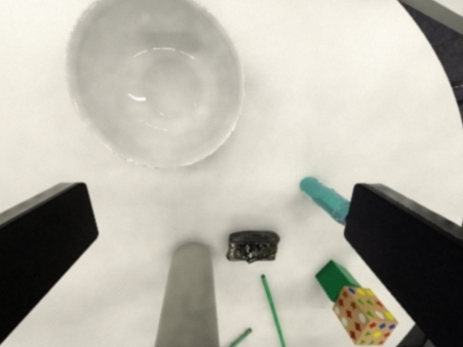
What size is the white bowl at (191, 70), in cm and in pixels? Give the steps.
Actual span: about 15.2 cm
Edges: (93, 136), (215, 14)
Apparent span = sqrt((215 - 93)^2 + (136 - 14)^2) = 173 px
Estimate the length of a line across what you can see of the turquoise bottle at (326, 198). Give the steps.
Actual span: about 3.2 cm
Edges: (319, 207), (334, 190)
Apparent span = sqrt((334 - 319)^2 + (207 - 190)^2) = 23 px
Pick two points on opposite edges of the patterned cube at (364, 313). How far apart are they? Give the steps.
Actual span: about 7.6 cm
Edges: (345, 331), (380, 301)
Apparent span = sqrt((380 - 345)^2 + (331 - 301)^2) = 46 px
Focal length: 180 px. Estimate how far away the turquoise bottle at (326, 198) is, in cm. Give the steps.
Distance from the camera = focal length * actual span / apparent span = 180 * 3.2 / 23 = 25.0 cm
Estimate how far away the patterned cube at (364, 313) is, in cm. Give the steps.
Distance from the camera = focal length * actual span / apparent span = 180 * 7.6 / 46 = 29.7 cm
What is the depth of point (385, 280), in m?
0.047
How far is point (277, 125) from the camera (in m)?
0.272
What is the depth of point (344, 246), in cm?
36.3
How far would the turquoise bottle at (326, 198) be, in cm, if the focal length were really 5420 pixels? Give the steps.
Distance from the camera = focal length * actual span / apparent span = 5420 * 3.2 / 23 = 754.1 cm
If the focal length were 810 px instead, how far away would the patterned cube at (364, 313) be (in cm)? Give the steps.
Distance from the camera = focal length * actual span / apparent span = 810 * 7.6 / 46 = 133.8 cm
